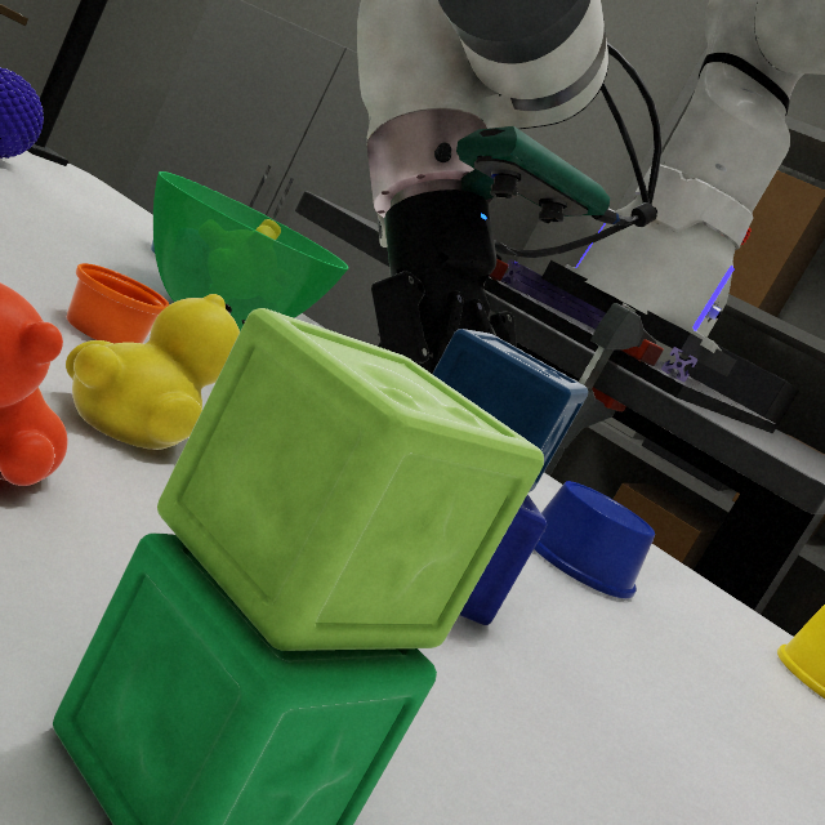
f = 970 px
teleop here, will the light green block at pixel 362,511 fit between the pads at 4 centimeters open?
Answer:
No
What's the distance to the yellow duck toy at pixel 178,357 from the camera position?
Answer:
About 42.3 centimeters
Length of the straight line joining the yellow duck toy at pixel 178,357 and the light green block at pixel 362,511?
Answer:
About 25.8 centimeters
